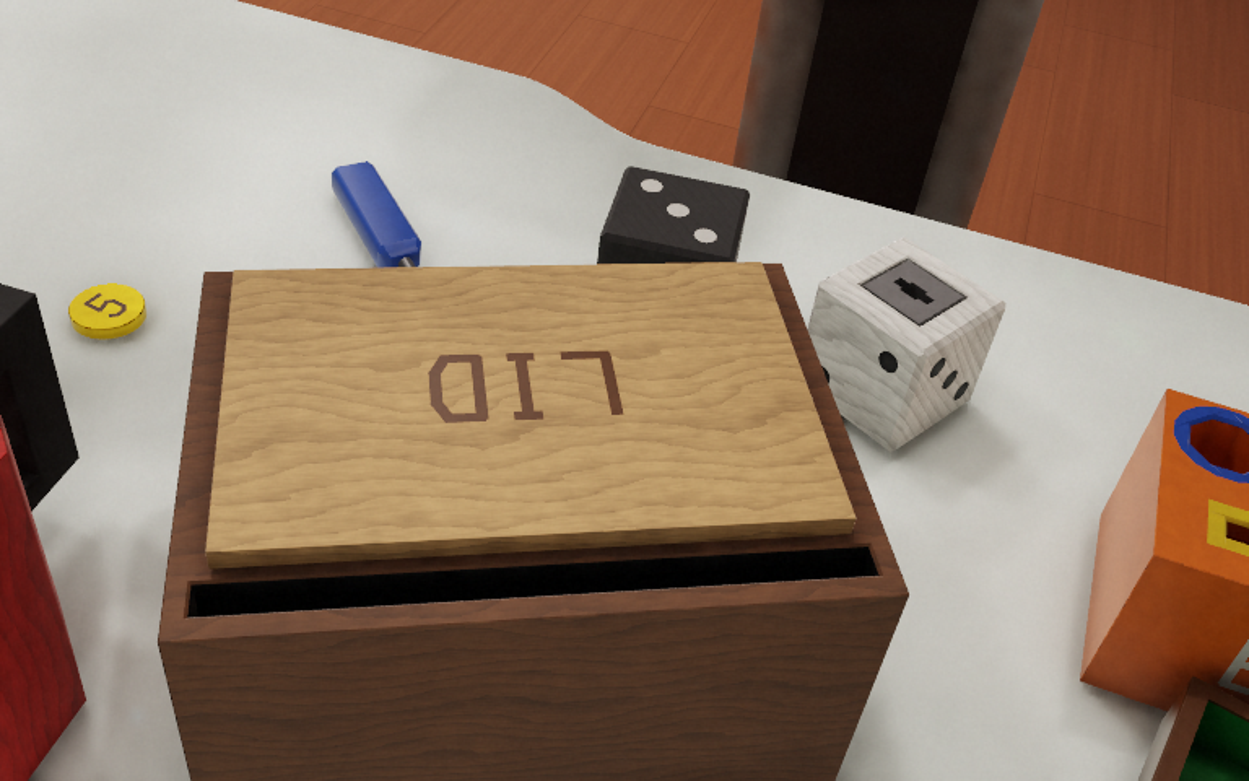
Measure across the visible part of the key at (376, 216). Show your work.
Actual size ≈ 1.9 cm
Edge pixels: (355, 229), (398, 204)
Size in pixels = √((398 - 355)² + (229 - 204)²) = 50 px
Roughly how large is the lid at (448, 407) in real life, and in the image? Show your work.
Actual size ≈ 15.0 cm
Edge pixels: (218, 420), (807, 388)
Size in pixels = √((807 - 218)² + (420 - 388)²) = 590 px
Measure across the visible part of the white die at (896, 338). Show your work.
Actual size ≈ 6.5 cm
Edge pixels: (845, 417), (945, 263)
Size in pixels = √((945 - 845)² + (417 - 263)²) = 184 px
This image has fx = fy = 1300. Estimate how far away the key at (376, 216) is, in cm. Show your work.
Depth = focal length × actual size / size in pixels = 1300 × 1.9 / 50 = 49.4 cm
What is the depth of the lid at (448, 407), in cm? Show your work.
Depth = focal length × actual size / size in pixels = 1300 × 15.0 / 590 = 33.1 cm
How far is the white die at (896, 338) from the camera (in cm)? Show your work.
Depth = focal length × actual size / size in pixels = 1300 × 6.5 / 184 = 45.9 cm
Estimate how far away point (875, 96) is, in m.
0.840
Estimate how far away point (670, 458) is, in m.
0.321
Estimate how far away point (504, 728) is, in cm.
31.7
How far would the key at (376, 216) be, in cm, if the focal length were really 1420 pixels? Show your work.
Depth = focal length × actual size / size in pixels = 1420 × 1.9 / 50 = 54.0 cm
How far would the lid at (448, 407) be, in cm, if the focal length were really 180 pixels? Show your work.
Depth = focal length × actual size / size in pixels = 180 × 15.0 / 590 = 4.6 cm
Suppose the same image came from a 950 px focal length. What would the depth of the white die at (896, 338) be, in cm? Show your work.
Depth = focal length × actual size / size in pixels = 950 × 6.5 / 184 = 33.6 cm
